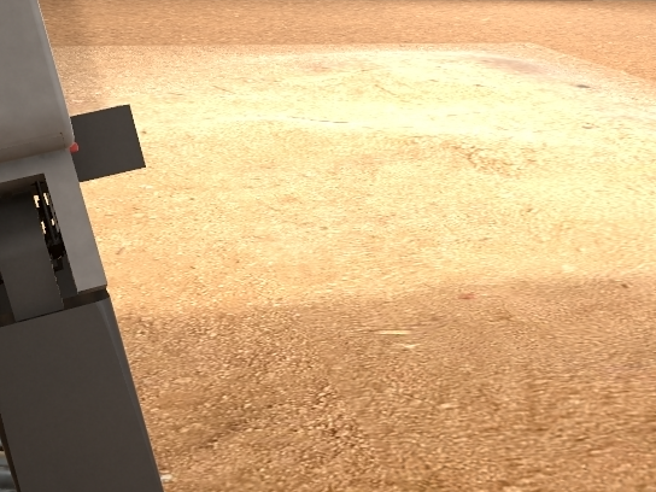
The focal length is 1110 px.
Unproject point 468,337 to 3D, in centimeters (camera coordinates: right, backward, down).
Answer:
(11.2, -87.8, 7.3)

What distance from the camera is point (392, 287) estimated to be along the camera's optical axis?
100.0cm

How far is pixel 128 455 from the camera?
1.111 feet

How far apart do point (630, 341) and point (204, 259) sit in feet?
1.36

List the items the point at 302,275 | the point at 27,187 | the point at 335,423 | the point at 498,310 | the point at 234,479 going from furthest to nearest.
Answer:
1. the point at 302,275
2. the point at 498,310
3. the point at 335,423
4. the point at 234,479
5. the point at 27,187

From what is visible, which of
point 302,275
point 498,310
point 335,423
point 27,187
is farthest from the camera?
point 302,275

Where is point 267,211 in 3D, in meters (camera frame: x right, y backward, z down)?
(-0.066, -1.222, -0.037)

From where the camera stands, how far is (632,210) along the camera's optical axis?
1.25m

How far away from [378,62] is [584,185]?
937 mm

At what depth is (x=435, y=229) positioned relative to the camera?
3.772 feet

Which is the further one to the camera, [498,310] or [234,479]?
[498,310]

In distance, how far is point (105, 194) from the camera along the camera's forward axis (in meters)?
1.27

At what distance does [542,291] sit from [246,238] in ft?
1.05

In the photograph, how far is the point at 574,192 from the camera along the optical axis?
1296 mm

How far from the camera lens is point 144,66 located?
216.0 cm

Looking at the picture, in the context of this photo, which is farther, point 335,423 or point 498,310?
point 498,310

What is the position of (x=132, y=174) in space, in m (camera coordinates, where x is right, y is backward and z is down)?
(-0.234, -1.356, -0.085)

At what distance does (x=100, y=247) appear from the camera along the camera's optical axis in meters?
1.11

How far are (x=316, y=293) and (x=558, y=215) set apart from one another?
13.38 inches

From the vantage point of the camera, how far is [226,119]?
1.64 m

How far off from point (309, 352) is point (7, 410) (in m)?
0.55

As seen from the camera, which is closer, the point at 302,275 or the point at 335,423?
the point at 335,423

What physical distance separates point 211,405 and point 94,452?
0.45 meters
